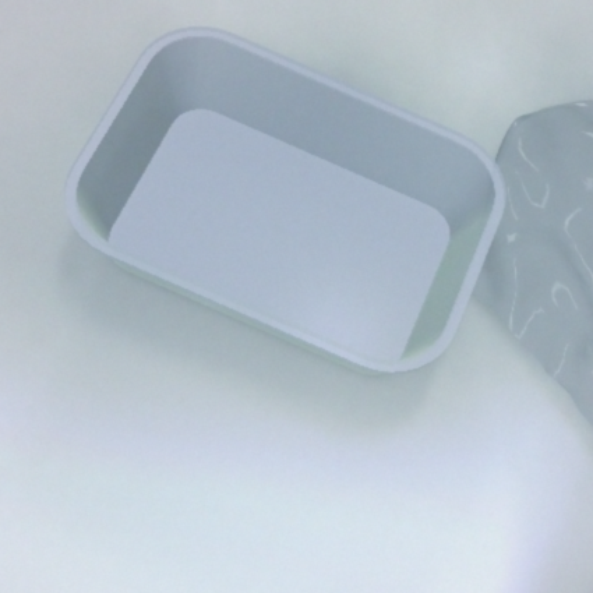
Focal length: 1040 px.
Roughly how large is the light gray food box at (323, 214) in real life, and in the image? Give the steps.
Actual size ≈ 17.0 cm
Edges: (102, 118), (475, 281)
Size in pixels = √((475 − 102)² + (281 − 118)²) = 407 px
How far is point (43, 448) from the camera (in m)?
0.426
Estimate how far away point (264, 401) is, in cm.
44.8
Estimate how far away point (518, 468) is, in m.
0.456
